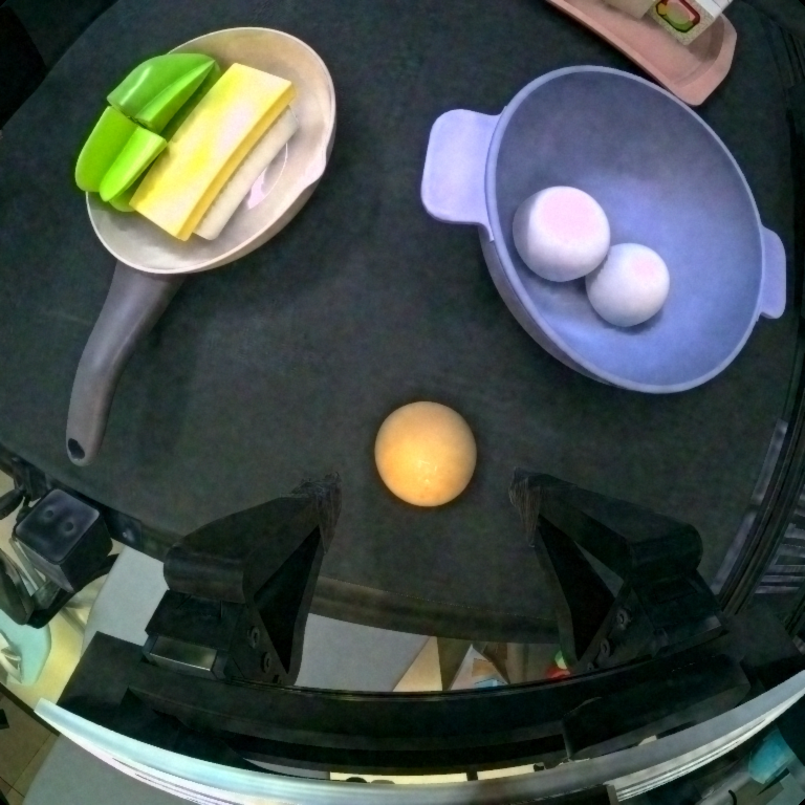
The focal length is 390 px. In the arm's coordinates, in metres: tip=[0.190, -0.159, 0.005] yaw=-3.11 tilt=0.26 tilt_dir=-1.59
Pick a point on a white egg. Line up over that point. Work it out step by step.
White egg: at (551, 226)
Where the gripper would land: (423, 461)
Error right in the image ≈ 0.046 m
Error up in the image ≈ 0.095 m
Image right, in the arm's axes = (cos(yaw), sin(yaw)) = (cos(-3.11), sin(-3.11)) = (-1.000, -0.032)
Image up, in the arm's axes = (-sin(yaw), cos(yaw)) = (0.032, -1.000)
Move = error right × image right + error up × image up = 0.046 × (-1.000, -0.032) + 0.095 × (0.032, -1.000) = (-0.043, -0.096) m
Goal = tip + move = (0.190, -0.159) + (-0.043, -0.096) = (0.147, -0.255) m
Distance to move = √((-0.043)² + (-0.096)²) = 0.105 m
Lined up to begin with (within 0.02 m)? 0.105 ≥ 0.02, so no
